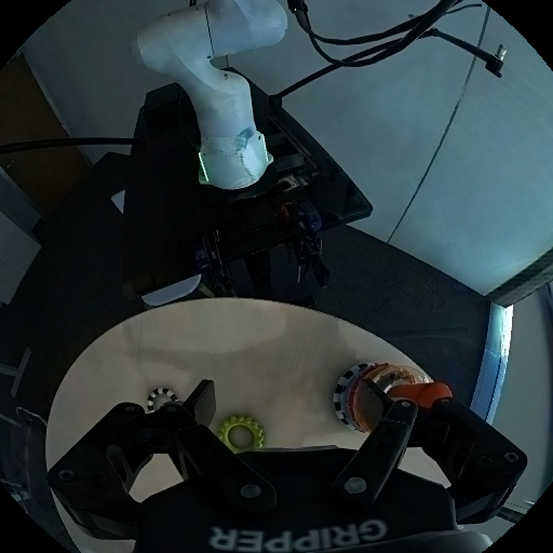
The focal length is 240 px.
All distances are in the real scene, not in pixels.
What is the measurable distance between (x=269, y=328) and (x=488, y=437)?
339 millimetres

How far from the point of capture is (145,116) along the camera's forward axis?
72.3 cm

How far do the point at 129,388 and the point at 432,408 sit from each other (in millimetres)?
437

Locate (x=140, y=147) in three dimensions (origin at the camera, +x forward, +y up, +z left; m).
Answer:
(0.686, 0.477, 0.501)

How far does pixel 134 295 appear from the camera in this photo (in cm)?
46.0

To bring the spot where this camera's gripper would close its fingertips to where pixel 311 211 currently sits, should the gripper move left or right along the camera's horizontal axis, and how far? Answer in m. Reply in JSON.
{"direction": "right", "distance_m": 0.065}

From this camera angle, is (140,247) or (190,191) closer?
(140,247)

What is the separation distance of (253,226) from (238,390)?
33.0 centimetres

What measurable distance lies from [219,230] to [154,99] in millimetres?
863

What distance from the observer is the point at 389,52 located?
0.084 metres

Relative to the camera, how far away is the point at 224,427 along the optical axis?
0.297m

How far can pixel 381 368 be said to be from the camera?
0.804ft

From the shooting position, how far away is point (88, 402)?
313 mm

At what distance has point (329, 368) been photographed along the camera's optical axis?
339mm

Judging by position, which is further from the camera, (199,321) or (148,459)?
(199,321)

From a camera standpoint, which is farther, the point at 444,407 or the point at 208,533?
the point at 444,407

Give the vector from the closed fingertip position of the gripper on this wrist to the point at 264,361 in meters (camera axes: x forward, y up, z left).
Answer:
(0.209, -0.059, 0.025)

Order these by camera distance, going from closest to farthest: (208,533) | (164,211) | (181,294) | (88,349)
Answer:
(208,533), (88,349), (164,211), (181,294)

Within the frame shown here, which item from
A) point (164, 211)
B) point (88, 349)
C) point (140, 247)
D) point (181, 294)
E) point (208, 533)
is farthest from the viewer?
point (181, 294)

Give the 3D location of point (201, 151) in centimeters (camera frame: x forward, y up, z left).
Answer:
(43.6, 26.3, 15.8)

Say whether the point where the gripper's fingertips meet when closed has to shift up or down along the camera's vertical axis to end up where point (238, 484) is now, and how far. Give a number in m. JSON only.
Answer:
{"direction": "up", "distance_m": 0.021}

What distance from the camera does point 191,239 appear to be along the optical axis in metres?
0.495

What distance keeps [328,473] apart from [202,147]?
53.2 cm

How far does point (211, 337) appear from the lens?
36.7 cm

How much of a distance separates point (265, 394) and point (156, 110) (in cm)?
106.9

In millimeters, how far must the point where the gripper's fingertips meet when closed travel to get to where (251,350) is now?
226

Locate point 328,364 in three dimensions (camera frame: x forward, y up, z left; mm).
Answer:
(342, -135, -81)
